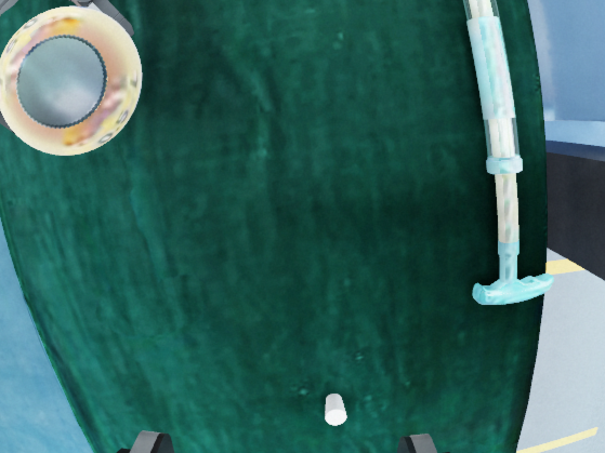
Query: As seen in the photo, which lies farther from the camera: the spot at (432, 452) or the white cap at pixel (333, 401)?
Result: The white cap at pixel (333, 401)
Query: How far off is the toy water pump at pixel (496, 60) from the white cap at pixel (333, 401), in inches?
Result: ~12.5 inches
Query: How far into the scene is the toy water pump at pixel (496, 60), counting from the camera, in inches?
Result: ~10.3 inches
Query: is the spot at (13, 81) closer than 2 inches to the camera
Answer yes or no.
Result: No
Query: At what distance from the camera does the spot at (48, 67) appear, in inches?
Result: ~3.8 inches
